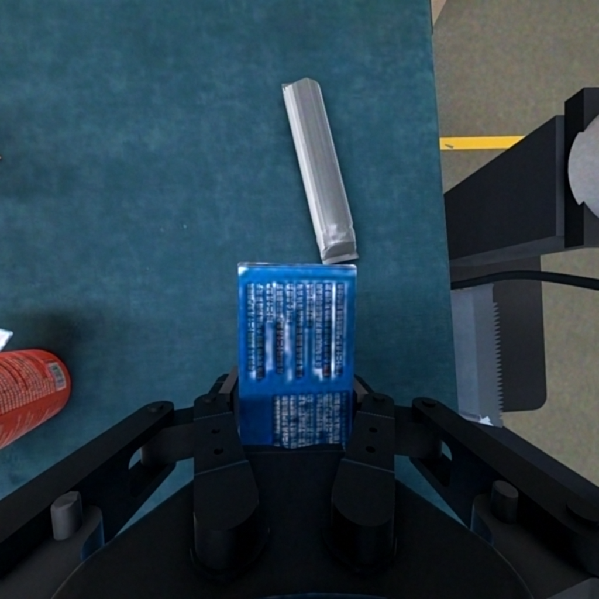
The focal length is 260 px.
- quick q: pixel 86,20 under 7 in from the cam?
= no
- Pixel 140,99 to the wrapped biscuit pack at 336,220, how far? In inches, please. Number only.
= 10.6
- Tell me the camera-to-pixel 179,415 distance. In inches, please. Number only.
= 4.0
